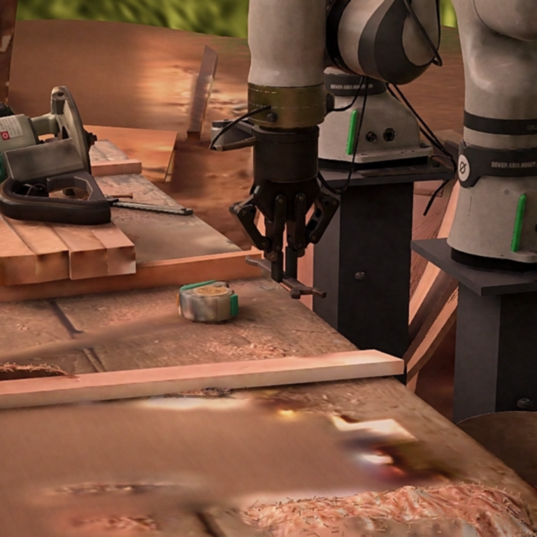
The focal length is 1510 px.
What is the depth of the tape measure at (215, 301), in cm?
188.1
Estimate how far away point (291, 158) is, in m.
1.705
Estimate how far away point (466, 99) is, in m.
1.959
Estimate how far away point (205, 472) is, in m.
1.378
